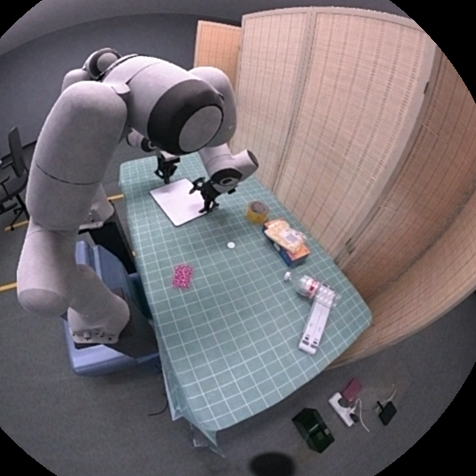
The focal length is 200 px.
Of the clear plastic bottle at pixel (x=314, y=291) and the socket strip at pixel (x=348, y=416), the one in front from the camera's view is the clear plastic bottle.
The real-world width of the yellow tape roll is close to 9 centimeters.
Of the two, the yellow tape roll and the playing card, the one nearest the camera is the playing card.
